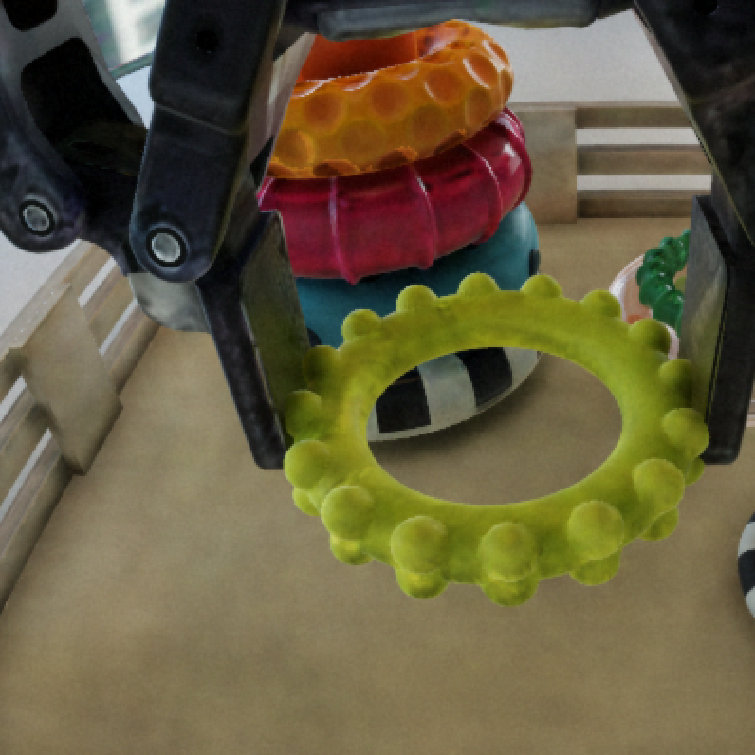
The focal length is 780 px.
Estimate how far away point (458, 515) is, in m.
0.102
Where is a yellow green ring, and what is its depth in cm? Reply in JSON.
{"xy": [365, 368], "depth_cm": 12.9}
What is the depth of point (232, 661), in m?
0.170
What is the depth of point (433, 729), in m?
0.153
